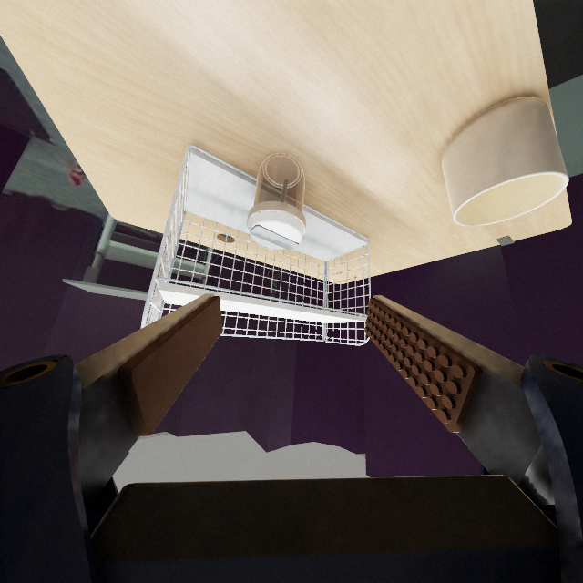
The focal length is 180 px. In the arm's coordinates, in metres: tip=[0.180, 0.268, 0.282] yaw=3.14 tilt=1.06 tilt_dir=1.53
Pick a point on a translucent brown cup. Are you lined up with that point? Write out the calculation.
Translucent brown cup: at (281, 187)
Going straight down, the gripper lands at: (310, 53)
Gap right in the picture ≈ -0.022 m
Gap up in the picture ≈ -0.085 m
Picture right, in the arm's axes = (cos(yaw), sin(yaw)) = (cos(3.14), sin(3.14)) = (-1.000, 0.002)
Picture up, in the arm's axes = (-sin(yaw), cos(yaw)) = (-0.002, -1.000)
Move = gap right × picture right + gap up × picture up = -0.022 × (-1.000, 0.002) + (-0.085) × (-0.002, -1.000) = (0.022, 0.085) m
Goal = tip + move = (0.180, 0.268) + (0.022, 0.085) = (0.202, 0.353) m
Length of the move = √(0.022² + 0.085²) = 0.088 m
Lined up (within 0.02 m)? 0.088 ≥ 0.02, so no
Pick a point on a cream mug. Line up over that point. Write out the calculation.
Cream mug: at (493, 162)
Going straight down, the gripper lands at: (310, 53)
Gap right in the picture ≈ 0.183 m
Gap up in the picture ≈ -0.028 m
Picture right, in the arm's axes = (cos(yaw), sin(yaw)) = (cos(3.14), sin(3.14)) = (-1.000, 0.002)
Picture up, in the arm's axes = (-sin(yaw), cos(yaw)) = (-0.002, -1.000)
Move = gap right × picture right + gap up × picture up = 0.183 × (-1.000, 0.002) + (-0.028) × (-0.002, -1.000) = (-0.183, 0.028) m
Goal = tip + move = (0.180, 0.268) + (-0.183, 0.028) = (-0.003, 0.296) m
Length of the move = √((-0.183)² + 0.028²) = 0.185 m
Lined up already (within 0.02 m)? 0.185 ≥ 0.02, so no
